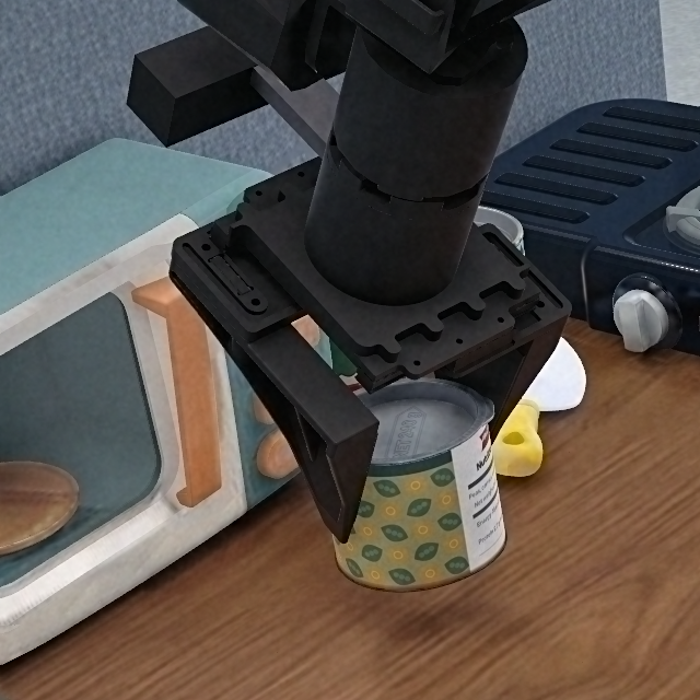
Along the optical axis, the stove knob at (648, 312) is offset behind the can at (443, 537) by 21.5 cm.
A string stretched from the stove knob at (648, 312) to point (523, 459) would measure 12.2 cm.
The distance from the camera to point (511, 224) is 115.6 cm.
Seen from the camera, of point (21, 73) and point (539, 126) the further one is point (539, 126).
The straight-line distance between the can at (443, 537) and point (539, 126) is 44.2 cm.
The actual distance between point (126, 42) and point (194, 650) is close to 28.0 cm.
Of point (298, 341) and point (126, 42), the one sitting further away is point (126, 42).
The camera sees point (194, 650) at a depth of 96.2 cm.
